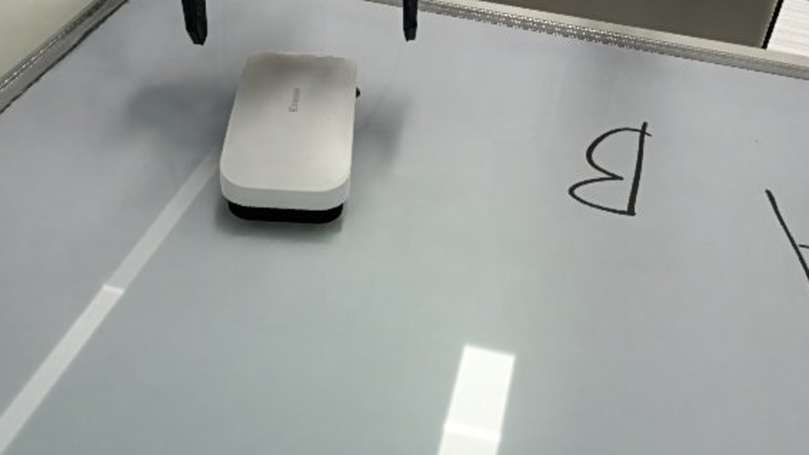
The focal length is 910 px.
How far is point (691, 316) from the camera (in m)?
0.401
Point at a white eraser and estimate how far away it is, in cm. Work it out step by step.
Pixel: (279, 160)
Edge pixels: (225, 132), (352, 141)
Apparent size = √((352 - 225)² + (141 - 132)²) = 127 px
True size ≈ 6.0 cm
Depth = focal length × true size / apparent size = 910 × 6.0 / 127 = 43.0 cm
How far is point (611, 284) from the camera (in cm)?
41.3
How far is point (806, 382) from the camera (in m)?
0.376
